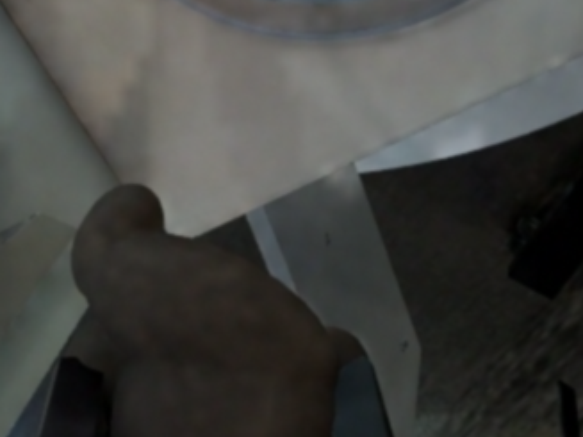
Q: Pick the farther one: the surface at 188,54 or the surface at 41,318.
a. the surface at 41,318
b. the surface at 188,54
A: b
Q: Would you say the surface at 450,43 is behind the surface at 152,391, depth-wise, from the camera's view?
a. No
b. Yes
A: b
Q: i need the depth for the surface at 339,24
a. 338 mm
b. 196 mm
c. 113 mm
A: a
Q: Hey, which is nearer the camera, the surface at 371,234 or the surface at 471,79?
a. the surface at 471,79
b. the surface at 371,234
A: a
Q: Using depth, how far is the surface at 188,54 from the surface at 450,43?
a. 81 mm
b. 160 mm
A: a
